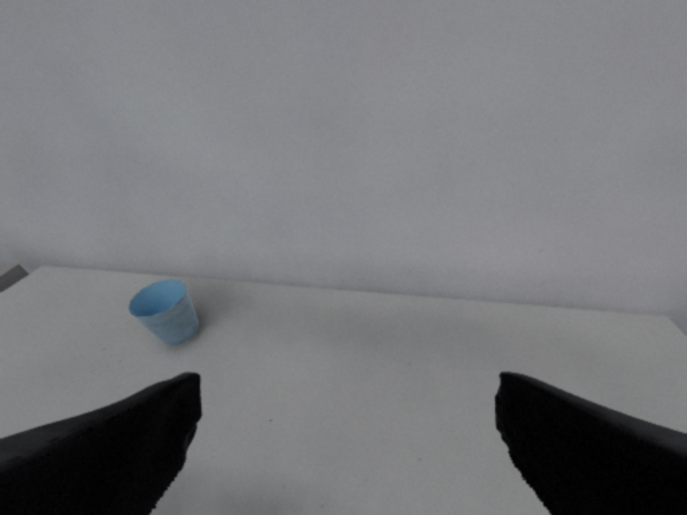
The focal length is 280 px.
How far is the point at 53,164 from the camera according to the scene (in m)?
0.440

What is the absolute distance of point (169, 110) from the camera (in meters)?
0.359

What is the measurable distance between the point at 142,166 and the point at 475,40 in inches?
18.04

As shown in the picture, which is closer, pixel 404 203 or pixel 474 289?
pixel 404 203

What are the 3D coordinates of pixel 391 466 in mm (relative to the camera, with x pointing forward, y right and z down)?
(298, 51, 223)

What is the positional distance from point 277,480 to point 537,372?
0.347 meters

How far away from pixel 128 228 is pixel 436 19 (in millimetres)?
559

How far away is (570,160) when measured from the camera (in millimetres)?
321

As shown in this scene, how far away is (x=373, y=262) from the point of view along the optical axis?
0.459m

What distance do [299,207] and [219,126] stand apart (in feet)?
0.476

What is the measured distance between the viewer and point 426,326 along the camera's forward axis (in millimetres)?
438

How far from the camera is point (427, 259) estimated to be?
1.439 ft

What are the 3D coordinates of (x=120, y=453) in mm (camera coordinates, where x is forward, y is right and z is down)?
(60, -48, 43)

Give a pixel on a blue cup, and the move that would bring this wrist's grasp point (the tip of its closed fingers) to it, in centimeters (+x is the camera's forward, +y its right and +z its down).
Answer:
(153,301), offset (33.6, -29.6, 2.0)

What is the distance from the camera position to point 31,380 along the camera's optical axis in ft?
1.300

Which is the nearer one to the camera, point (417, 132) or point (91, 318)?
point (417, 132)

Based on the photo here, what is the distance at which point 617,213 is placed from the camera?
13.76 inches

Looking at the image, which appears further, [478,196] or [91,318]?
[91,318]
